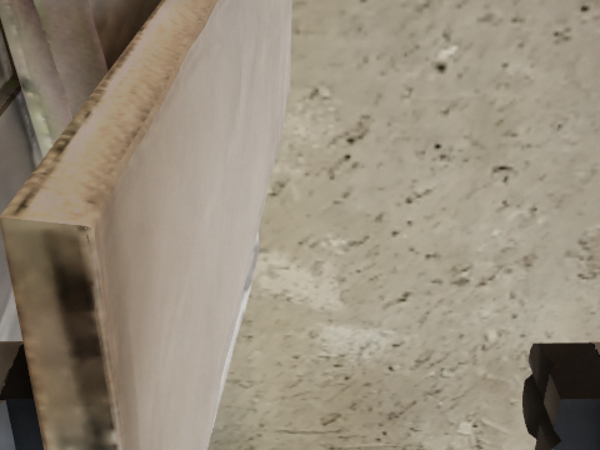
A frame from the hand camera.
The long rectangular slab @ (163, 288) and the spot at (40, 176) differ in depth, and the closer of them is the spot at (40, 176).
From where the picture was taken, the spot at (105, 190) is about 120 millimetres away.
In the depth comparison of the spot at (260, 73) and the spot at (126, 146), the closer one is the spot at (126, 146).
The distance from the camera to the spot at (160, 129) is 148 millimetres.
Along the camera's viewing axis, the spot at (84, 268) is 115 millimetres out.
In this image, the depth of the spot at (71, 246) is roughly 113 millimetres.
A straight line from the long rectangular slab @ (163, 288) to the spot at (260, 73) would be 148 millimetres long.
